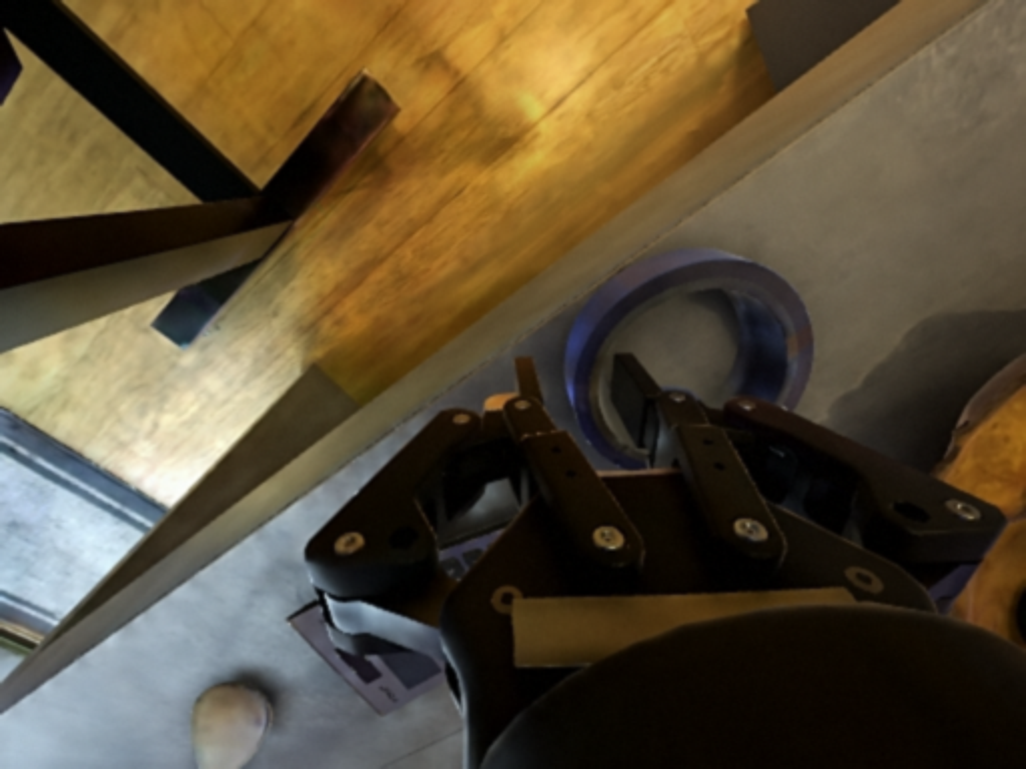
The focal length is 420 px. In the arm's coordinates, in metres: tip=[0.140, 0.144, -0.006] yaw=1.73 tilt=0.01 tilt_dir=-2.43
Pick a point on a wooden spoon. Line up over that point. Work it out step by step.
Wooden spoon: at (219, 727)
Where the gripper would land: (565, 360)
Offset right in the image ≈ -0.231 m
Offset up in the image ≈ -0.263 m
Image right, in the arm's axes = (cos(yaw), sin(yaw)) = (cos(1.73), sin(1.73)) = (-0.159, 0.987)
Image up, in the arm's axes = (-sin(yaw), cos(yaw)) = (-0.987, -0.159)
Move = offset right × image right + offset up × image up = -0.231 × (-0.159, 0.987) + (-0.263) × (-0.987, -0.159) = (0.296, -0.186) m
Goal = tip + move = (0.140, 0.144) + (0.296, -0.186) = (0.436, -0.042) m
Length of the move = √(0.296² + (-0.186)²) = 0.350 m
Lined up before the move (within 0.02 m)? 0.350 ≥ 0.02, so no
